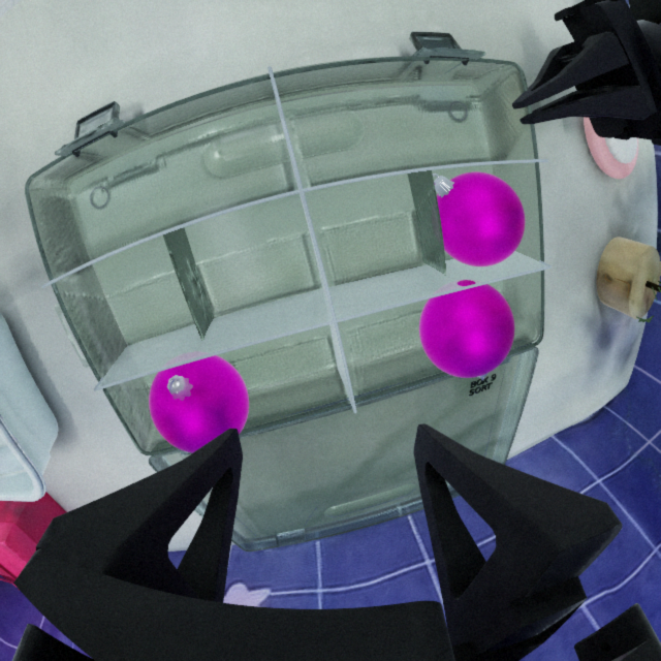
The actual distance between the magenta ornament ball seen at [465, 321] and the green artificial mini tree seen at [616, 279] is close to 21.8 cm.
The range from the camera to the green artificial mini tree seen at [616, 279] is 22.3 cm.
The point at [104, 403] appears at a camera distance of 21.1 cm.
The distance of the point at [218, 622] from the point at [568, 246] is about 32.4 cm.
Seen from the camera, the magenta ornament ball seen at [465, 321] lies at a depth of 15.6 cm.
Taking depth into account, the point at [104, 403] and the point at [443, 7] are 39.5 cm apart.
Relative to the camera, the point at [443, 7] sits at a depth of 14.1 cm.
